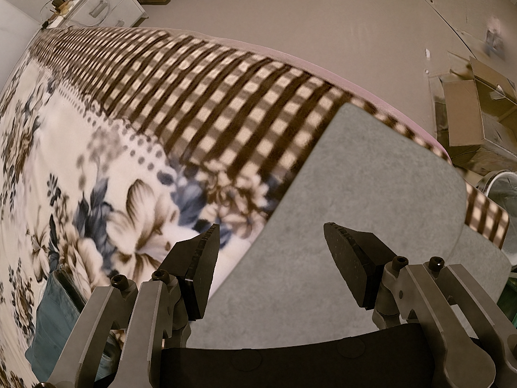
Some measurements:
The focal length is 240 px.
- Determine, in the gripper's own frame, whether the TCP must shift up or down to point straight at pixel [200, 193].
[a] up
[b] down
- b
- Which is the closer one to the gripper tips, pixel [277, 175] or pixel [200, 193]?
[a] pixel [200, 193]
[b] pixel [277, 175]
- b
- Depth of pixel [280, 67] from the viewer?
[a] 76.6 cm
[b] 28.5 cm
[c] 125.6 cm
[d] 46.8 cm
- b
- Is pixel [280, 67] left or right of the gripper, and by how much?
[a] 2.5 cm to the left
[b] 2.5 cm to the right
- b
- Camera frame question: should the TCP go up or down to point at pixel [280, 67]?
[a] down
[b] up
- b
